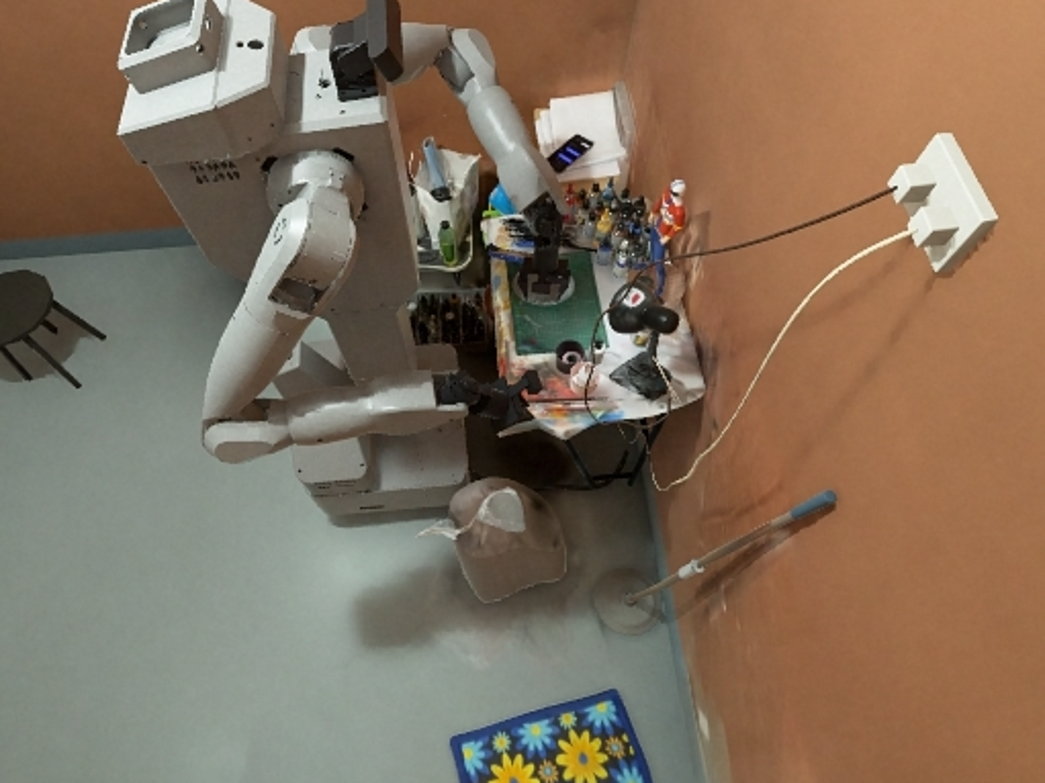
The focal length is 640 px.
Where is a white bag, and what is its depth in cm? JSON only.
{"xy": [459, 176], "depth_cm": 236.8}
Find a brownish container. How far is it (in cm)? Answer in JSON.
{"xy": [497, 563], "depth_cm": 182.0}
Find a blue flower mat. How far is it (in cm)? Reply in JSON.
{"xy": [534, 767], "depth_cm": 172.9}
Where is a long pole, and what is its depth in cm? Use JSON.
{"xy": [620, 595], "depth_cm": 189.1}
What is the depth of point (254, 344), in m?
1.036
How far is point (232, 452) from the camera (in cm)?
117.9
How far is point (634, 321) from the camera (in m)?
1.269
